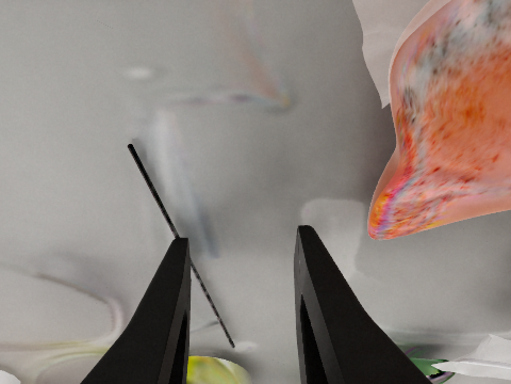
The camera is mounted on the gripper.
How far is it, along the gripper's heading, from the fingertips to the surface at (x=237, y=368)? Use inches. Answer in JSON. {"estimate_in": 0.2}
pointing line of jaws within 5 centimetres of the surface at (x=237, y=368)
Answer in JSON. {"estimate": false}
